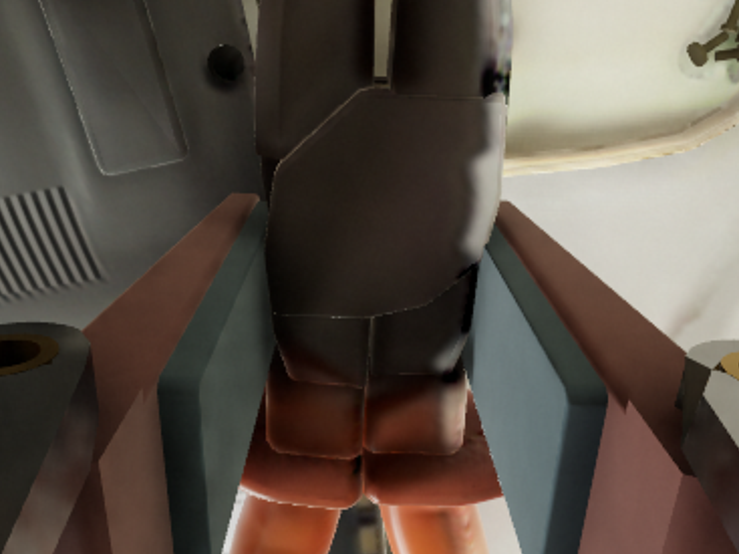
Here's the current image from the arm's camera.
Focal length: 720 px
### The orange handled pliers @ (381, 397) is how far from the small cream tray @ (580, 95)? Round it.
0.08 m.

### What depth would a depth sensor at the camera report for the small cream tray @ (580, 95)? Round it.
0.14 m.

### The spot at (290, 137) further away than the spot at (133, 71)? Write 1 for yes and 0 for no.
0

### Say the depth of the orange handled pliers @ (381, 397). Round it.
0.10 m.

